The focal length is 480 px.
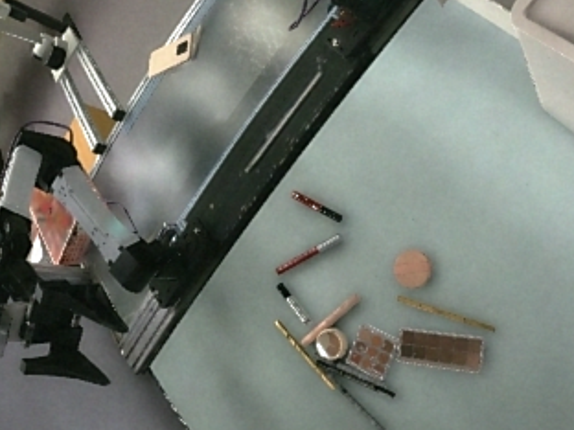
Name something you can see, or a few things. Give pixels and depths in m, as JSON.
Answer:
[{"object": "small square palette", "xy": [372, 348], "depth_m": 0.703}, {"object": "brown eyeshadow palette", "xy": [409, 351], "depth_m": 0.668}]

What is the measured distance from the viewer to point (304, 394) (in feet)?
2.551

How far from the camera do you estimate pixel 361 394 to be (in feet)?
2.354

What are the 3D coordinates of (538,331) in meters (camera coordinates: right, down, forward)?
(0.330, 0.165, 0.575)

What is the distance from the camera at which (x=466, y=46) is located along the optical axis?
2.230ft

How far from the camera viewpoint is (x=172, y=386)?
96.5 centimetres

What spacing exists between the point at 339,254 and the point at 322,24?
0.427m

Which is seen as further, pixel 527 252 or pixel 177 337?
pixel 177 337

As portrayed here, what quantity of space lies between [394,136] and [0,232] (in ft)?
2.032

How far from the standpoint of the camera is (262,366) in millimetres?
834

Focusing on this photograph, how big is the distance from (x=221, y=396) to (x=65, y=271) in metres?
0.535

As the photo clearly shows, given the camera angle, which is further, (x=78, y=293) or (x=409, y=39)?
(x=409, y=39)

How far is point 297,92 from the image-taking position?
860 millimetres

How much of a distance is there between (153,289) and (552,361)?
766 millimetres

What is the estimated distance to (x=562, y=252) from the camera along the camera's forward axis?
1.863 ft

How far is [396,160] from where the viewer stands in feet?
2.390

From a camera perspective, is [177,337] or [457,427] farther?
[177,337]

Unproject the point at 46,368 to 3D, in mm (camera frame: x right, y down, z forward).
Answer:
(-326, 205, 575)
